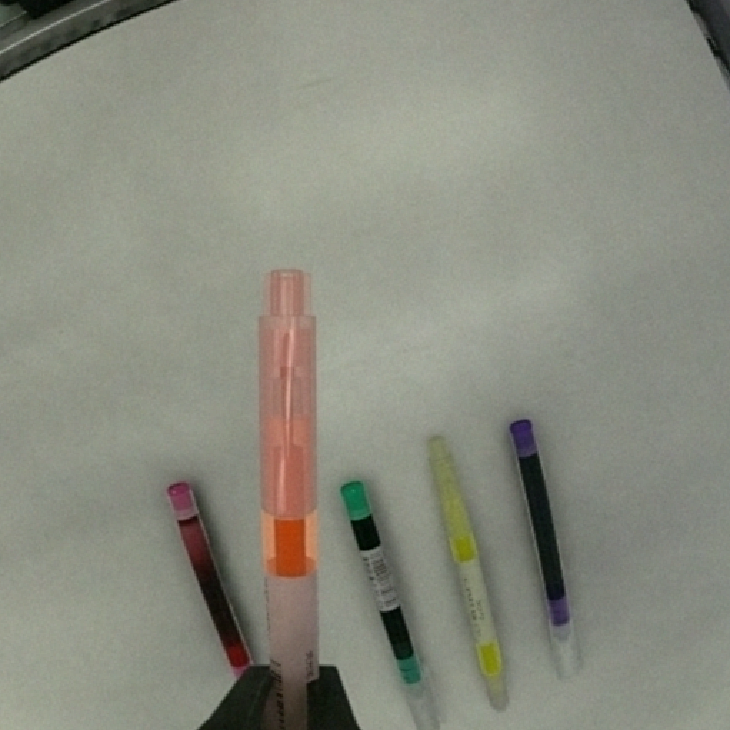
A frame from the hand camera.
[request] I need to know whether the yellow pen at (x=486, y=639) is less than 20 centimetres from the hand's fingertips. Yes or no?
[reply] Yes.
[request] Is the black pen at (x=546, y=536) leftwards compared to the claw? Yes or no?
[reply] No.
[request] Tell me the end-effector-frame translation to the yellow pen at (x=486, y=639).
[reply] It's 7.6 centimetres right, 3.2 centimetres down and 10.3 centimetres forward in the gripper's frame.
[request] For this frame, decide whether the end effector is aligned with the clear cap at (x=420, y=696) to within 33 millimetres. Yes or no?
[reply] No.
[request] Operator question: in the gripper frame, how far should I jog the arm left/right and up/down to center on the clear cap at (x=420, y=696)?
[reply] The alignment correction needed for the clear cap at (x=420, y=696) in the gripper's own frame is 4.8 centimetres right and 6.2 centimetres down.
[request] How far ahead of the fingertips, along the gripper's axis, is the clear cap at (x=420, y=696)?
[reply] Looks like 10.6 centimetres.
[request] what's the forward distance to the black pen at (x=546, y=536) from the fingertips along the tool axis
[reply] Approximately 9.4 centimetres.
